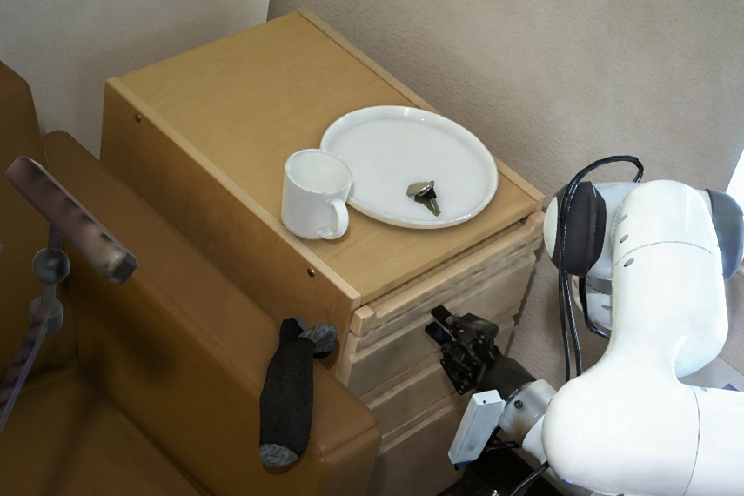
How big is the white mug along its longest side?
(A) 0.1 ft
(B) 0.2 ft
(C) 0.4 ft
C
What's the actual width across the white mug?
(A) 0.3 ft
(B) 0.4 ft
A
